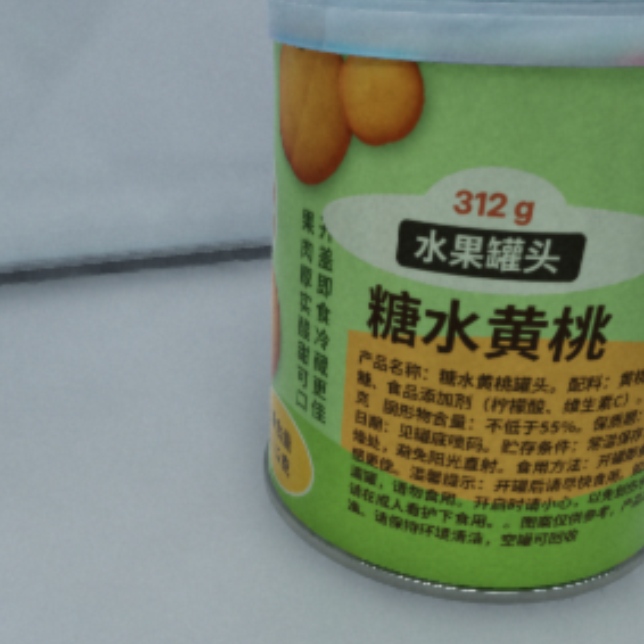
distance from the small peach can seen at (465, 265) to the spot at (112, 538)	8 centimetres
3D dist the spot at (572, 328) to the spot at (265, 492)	7 centimetres
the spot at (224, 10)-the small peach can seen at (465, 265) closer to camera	The small peach can seen at (465, 265)
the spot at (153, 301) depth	24 centimetres
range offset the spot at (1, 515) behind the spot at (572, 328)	3 centimetres
